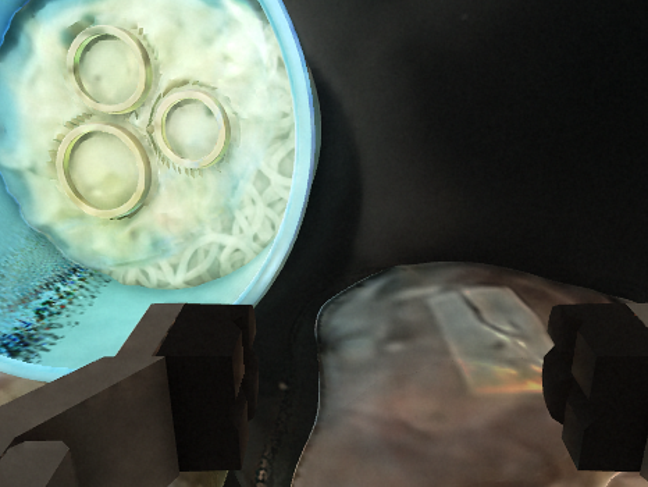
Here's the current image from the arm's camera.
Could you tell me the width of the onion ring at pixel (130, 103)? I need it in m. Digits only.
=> 0.035
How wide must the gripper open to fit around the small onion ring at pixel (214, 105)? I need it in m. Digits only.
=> 0.032
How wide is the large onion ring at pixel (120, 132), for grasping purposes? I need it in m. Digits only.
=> 0.042
